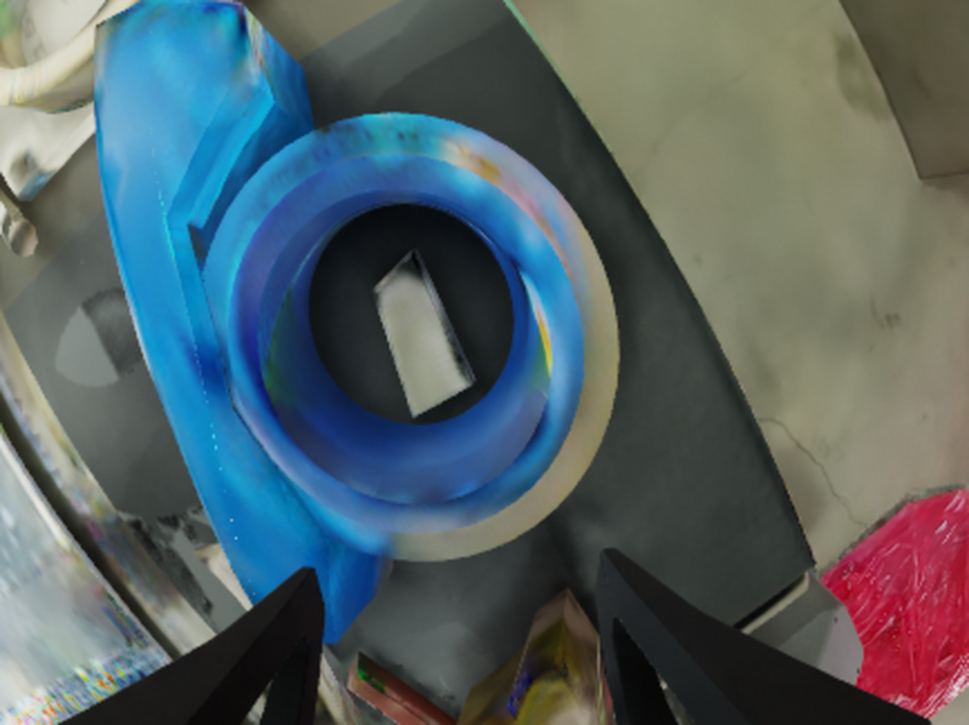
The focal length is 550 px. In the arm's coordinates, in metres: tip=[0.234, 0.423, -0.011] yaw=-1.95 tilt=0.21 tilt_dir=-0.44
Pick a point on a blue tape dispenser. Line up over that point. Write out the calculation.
Blue tape dispenser: at (305, 453)
Spot straight below the gripper: (457, 532)
Error right in the image ≈ -0.036 m
Error up in the image ≈ 0.022 m
Image right, in the arm's axes = (cos(yaw), sin(yaw)) = (cos(-1.95), sin(-1.95)) = (-0.370, -0.929)
Image up, in the arm's axes = (-sin(yaw), cos(yaw)) = (0.929, -0.370)
Move = error right * image right + error up * image up = -0.036 * (-0.370, -0.929) + 0.022 * (0.929, -0.370) = (0.034, 0.025) m
Goal = tip + move = (0.234, 0.423) + (0.034, 0.025) = (0.268, 0.448) m
Distance to move = sqrt(0.034^2 + 0.025^2) = 0.042 m
Lined up before moving (within 0.02 m)? 0.042 >= 0.02, so no
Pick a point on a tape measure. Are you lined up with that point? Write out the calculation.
Tape measure: at (542, 690)
Spot straight below the gripper: (457, 532)
Error right in the image ≈ 0.025 m
Error up in the image ≈ -0.068 m
Image right, in the arm's axes = (cos(yaw), sin(yaw)) = (cos(-1.95), sin(-1.95)) = (-0.370, -0.929)
Image up, in the arm's axes = (-sin(yaw), cos(yaw)) = (0.929, -0.370)
Move = error right * image right + error up * image up = 0.025 * (-0.370, -0.929) + (-0.068) * (0.929, -0.370) = (-0.072, 0.002) m
Goal = tip + move = (0.234, 0.423) + (-0.072, 0.002) = (0.162, 0.425) m
Distance to move = sqrt((-0.072)^2 + 0.002^2) = 0.072 m
Lined up (within 0.02 m)? 0.072 >= 0.02, so no
